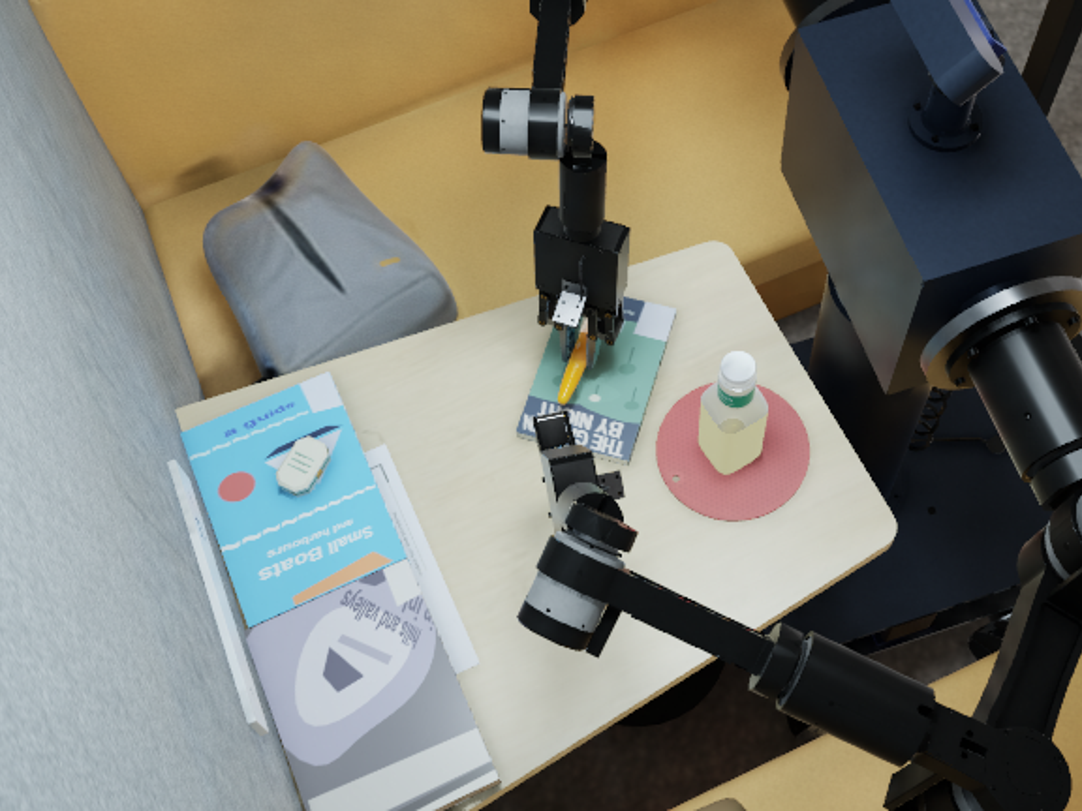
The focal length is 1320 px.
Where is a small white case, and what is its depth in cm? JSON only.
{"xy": [297, 483], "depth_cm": 147.5}
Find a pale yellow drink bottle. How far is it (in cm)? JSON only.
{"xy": [727, 442], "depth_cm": 141.8}
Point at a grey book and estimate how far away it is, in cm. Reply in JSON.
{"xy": [378, 659], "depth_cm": 140.6}
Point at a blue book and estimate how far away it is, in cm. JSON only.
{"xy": [243, 459], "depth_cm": 151.6}
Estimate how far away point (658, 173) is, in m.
2.044
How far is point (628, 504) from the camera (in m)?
1.500
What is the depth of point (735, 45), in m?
2.150
